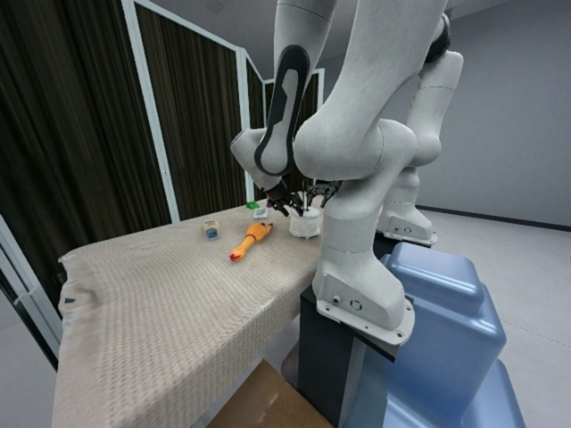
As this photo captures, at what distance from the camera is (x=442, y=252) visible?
56.3 centimetres

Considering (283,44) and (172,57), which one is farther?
(172,57)

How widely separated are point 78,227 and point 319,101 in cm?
180.8

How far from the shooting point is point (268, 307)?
16.44 inches

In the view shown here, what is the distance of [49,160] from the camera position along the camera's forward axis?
0.66 metres

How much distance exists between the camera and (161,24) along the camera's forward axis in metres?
0.89

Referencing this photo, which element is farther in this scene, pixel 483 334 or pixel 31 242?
pixel 31 242

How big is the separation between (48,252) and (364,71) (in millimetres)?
1179

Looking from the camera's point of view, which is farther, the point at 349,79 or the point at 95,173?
the point at 95,173

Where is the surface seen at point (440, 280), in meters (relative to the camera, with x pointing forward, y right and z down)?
(0.451, 0.398, 0.171)

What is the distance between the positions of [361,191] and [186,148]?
112.9 centimetres

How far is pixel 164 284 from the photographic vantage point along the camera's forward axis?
471 millimetres

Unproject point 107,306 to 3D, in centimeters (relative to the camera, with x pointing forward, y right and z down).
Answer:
(40.5, -41.1, 21.3)

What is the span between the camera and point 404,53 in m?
0.22

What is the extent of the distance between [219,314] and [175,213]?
3.075 ft

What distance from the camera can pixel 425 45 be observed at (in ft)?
0.74

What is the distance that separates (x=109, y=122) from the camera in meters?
0.79
